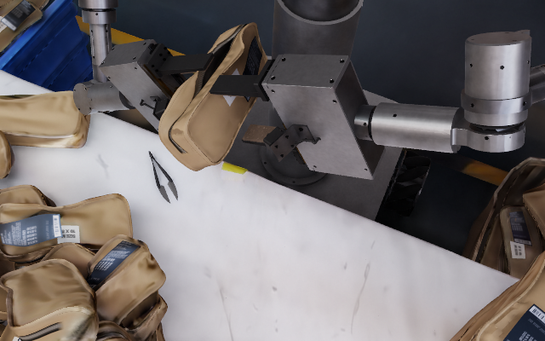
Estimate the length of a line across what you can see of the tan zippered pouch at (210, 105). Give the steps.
Real size ≈ 20.3 cm
Endpoints: (179, 162), (255, 23)
Size in pixels = √((255 - 179)² + (162 - 23)²) = 158 px
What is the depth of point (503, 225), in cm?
132.0
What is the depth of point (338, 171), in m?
0.68
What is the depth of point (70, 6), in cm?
162.6
